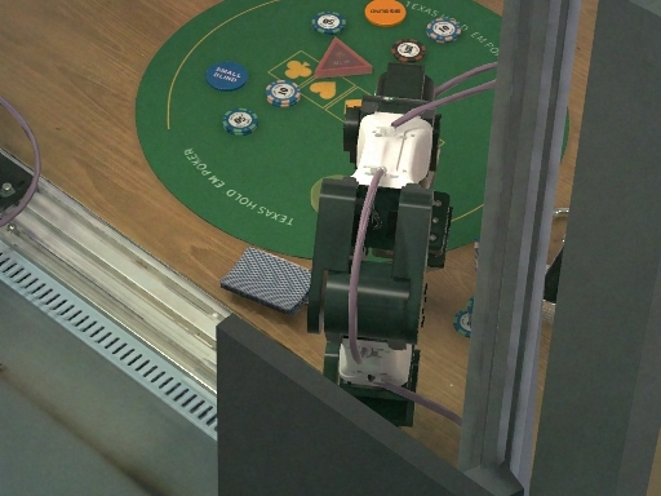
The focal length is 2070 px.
deeper object, the blue small blind button at [229, 80] vs the surface at [527, 155]:
The blue small blind button at [229, 80]
true distance the surface at [527, 155] to the orange big blind button at [386, 12]:
1.34 m
the blue small blind button at [229, 80] / the red triangular marker at [336, 66] distance:
0.12 m
camera range to the orange big blind button at [386, 12]:
2.45 m
distance camera to the blue green poker chip at [244, 118]:
2.31 m
